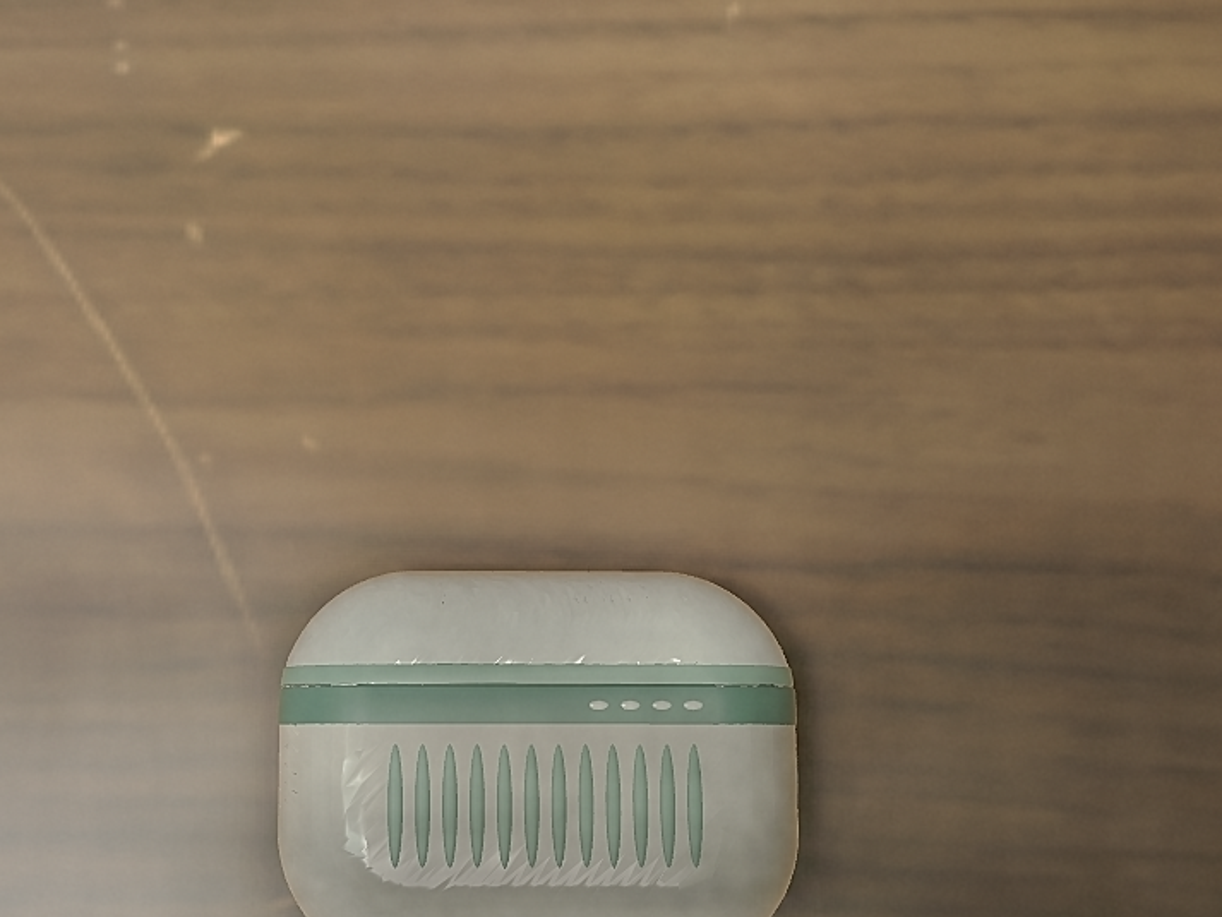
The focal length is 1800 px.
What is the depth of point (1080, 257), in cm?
23.0
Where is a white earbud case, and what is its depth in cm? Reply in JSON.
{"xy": [518, 755], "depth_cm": 19.9}
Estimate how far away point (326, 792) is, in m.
0.20
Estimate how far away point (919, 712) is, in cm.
22.2
